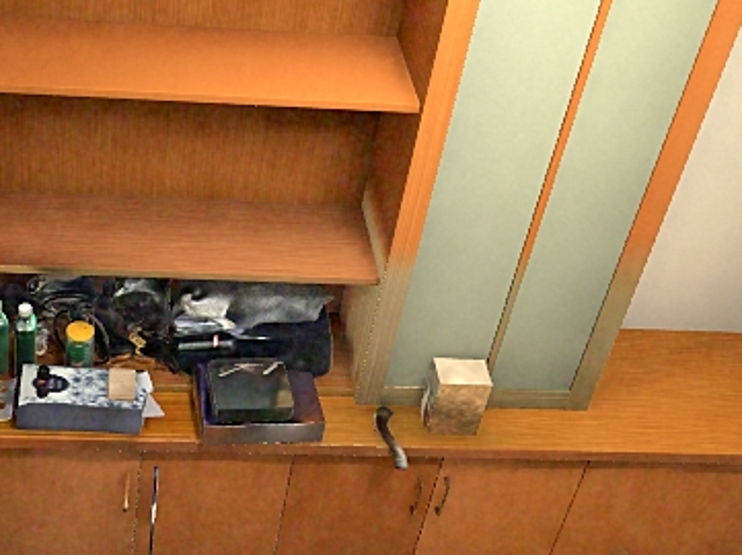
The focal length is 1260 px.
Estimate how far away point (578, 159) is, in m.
2.618
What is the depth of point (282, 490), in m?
3.083
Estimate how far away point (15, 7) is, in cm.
265.6
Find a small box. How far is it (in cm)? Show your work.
Pixel: (440, 412)
Opposite edges: (454, 433), (458, 360)
Span in the image = √((458 − 454)² + (433 − 360)²) = 73 px
Real span ≈ 18.1 cm
Distance from the camera = focal length × real span / span in the image = 1260 × 18.1 / 73 = 312.4 cm
